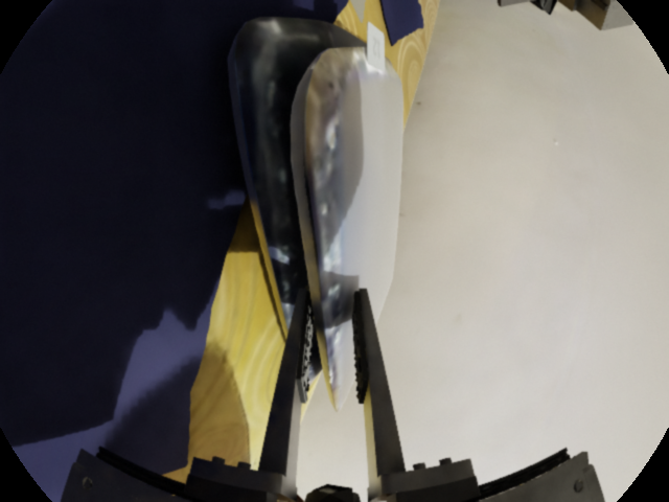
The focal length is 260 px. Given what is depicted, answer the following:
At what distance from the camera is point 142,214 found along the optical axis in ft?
0.245

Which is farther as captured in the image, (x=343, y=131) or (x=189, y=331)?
(x=189, y=331)

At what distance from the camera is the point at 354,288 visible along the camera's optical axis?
5.16 inches

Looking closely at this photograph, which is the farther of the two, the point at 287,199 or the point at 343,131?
the point at 287,199

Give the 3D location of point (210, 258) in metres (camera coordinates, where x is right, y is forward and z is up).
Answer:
(-0.057, 0.110, -0.004)

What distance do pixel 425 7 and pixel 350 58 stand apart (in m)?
0.454

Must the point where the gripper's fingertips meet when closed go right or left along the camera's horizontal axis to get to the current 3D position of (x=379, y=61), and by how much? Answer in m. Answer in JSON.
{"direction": "right", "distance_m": 0.025}

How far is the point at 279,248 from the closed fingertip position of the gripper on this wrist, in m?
0.043

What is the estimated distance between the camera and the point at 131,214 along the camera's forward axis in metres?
0.071

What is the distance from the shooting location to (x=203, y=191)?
0.096m

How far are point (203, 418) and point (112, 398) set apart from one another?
0.255ft

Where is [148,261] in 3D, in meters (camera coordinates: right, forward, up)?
(-0.070, 0.081, -0.004)

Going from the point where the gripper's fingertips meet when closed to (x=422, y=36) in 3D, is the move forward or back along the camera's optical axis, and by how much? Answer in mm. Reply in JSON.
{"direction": "forward", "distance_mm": 178}

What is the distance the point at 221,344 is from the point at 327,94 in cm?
13.8

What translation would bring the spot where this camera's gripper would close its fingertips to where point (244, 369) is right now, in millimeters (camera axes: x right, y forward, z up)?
(-62, 25, -53)

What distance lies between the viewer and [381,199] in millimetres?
151

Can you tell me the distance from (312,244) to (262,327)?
0.107 m

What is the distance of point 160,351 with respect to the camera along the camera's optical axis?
9.2 cm

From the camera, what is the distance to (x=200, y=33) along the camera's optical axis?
0.216ft

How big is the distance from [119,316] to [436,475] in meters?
0.116

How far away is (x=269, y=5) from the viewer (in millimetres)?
84

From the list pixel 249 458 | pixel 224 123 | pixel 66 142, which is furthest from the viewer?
pixel 249 458

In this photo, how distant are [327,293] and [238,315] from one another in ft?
0.235

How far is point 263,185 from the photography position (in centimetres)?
9.7

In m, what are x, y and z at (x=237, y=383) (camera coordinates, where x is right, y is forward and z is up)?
(-0.067, 0.156, -0.092)

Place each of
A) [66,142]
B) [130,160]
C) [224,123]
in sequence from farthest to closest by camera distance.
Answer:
[224,123]
[130,160]
[66,142]

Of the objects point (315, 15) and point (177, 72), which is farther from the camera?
point (315, 15)
